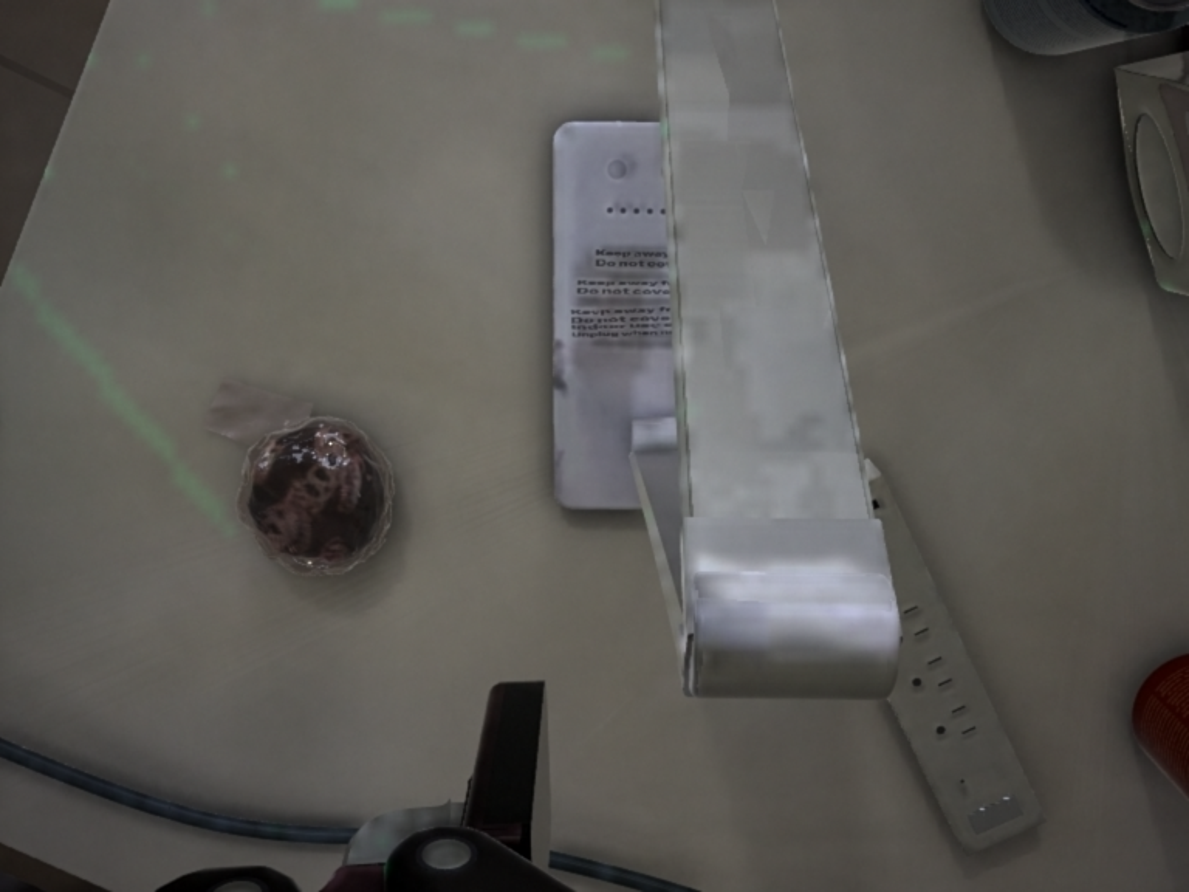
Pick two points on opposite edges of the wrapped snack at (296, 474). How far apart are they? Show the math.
Real size ≈ 7.0 cm
Edge pixels: (260, 551), (324, 416)
Size in pixels = √((324 − 260)² + (551 − 416)²) = 149 px
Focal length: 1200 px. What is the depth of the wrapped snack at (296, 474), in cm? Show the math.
Distance = focal length × real size ÷ size in pixels = 1200 × 7.0 ÷ 149 = 56.4 cm
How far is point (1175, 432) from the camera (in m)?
0.580
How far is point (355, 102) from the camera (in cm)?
54.8
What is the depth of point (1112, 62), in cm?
54.1
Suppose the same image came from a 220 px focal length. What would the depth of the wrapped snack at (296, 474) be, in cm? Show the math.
Distance = focal length × real size ÷ size in pixels = 220 × 7.0 ÷ 149 = 10.3 cm
